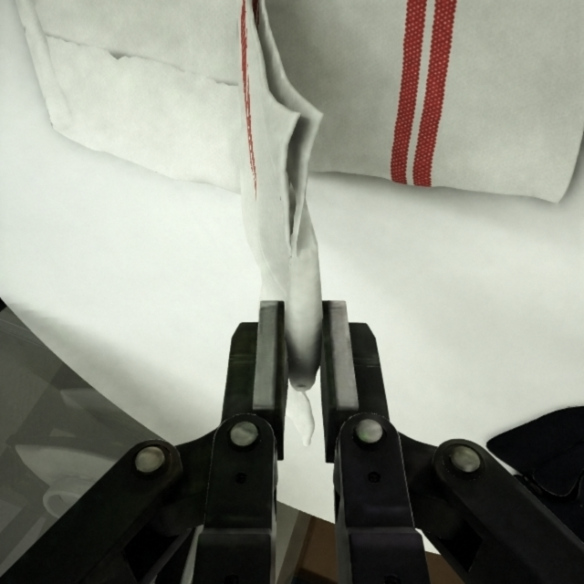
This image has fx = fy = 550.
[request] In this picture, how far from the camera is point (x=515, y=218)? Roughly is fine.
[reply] 13 in.
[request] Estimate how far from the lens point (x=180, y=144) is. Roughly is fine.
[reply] 13 in.
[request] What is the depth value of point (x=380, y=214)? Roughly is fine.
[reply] 14 in.
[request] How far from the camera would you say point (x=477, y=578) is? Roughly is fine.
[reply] 4 in.
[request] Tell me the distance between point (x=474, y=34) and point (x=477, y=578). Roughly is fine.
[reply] 10 in.
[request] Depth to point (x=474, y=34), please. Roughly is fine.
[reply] 10 in.
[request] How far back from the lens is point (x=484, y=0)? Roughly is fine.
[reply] 10 in.
